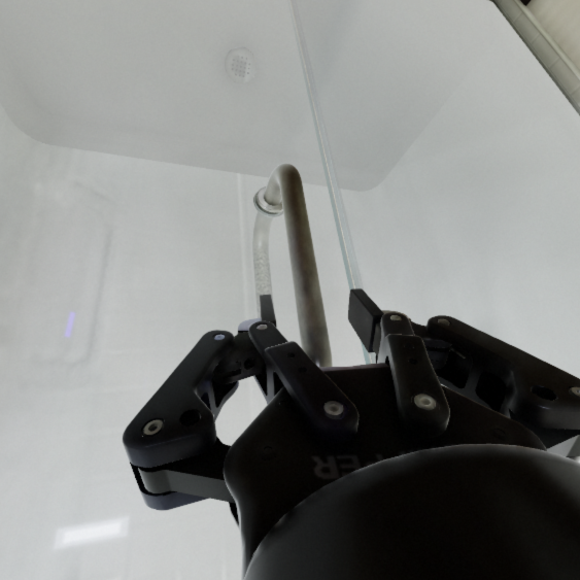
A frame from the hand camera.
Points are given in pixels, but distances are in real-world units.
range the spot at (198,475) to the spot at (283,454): 2.3 centimetres.
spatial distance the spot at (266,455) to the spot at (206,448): 1.8 centimetres.
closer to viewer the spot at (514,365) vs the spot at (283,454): The spot at (283,454).
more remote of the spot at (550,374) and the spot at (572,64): The spot at (572,64).
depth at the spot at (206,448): 7.3 centimetres.
